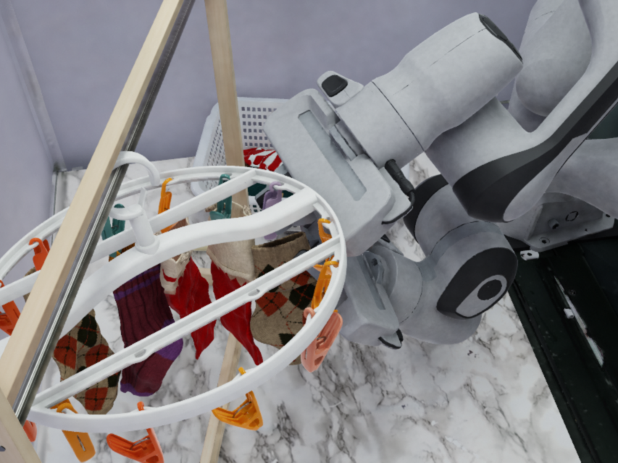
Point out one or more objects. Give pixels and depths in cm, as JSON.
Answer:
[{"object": "wooden stand", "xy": [55, 293], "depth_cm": 49.9}, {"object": "white oval hanger", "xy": [223, 223], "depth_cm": 70.0}]

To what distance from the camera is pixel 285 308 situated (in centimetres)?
90.7

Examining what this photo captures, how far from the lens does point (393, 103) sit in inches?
29.55

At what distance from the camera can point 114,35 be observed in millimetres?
1311

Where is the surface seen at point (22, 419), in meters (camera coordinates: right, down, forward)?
(-0.171, 0.112, 0.470)

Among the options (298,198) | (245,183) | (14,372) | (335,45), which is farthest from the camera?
(335,45)

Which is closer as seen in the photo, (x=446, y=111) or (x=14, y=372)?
(x=14, y=372)

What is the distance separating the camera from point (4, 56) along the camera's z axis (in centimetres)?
123.4

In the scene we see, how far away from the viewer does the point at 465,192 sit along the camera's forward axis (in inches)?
31.94

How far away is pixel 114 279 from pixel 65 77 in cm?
80.1

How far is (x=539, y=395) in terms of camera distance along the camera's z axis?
3.663ft

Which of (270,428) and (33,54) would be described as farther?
(33,54)

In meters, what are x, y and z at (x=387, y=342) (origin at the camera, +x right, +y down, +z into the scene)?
(0.085, 0.121, 0.859)

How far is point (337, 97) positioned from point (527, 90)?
36.9cm

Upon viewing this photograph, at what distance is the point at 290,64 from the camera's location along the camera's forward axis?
4.657ft

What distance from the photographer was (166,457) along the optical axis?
1061 millimetres

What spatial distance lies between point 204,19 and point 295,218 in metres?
0.698

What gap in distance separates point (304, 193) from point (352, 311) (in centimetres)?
15.9
